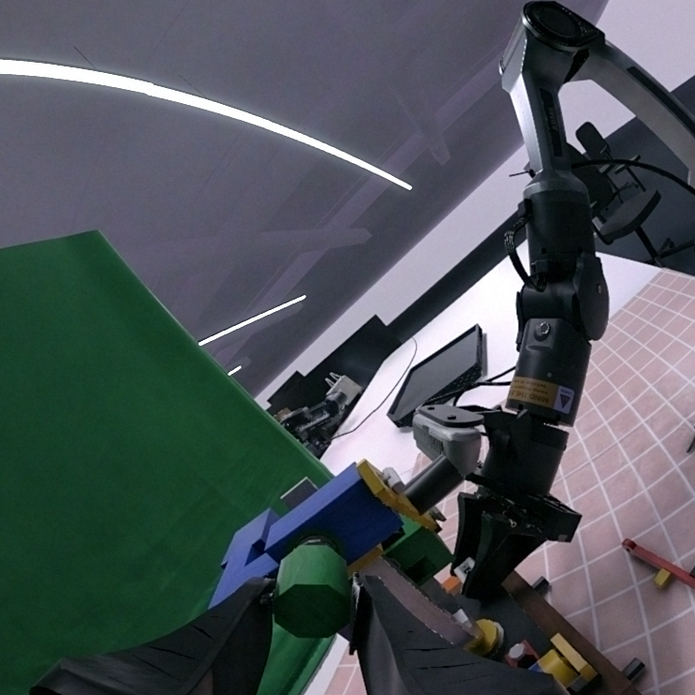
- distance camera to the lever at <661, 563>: 16.3 cm
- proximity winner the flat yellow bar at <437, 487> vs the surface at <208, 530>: the flat yellow bar at <437, 487>
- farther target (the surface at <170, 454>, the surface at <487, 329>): the surface at <487, 329>
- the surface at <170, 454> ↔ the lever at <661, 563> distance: 56.5 cm
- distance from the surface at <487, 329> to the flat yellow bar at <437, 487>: 120.3 cm
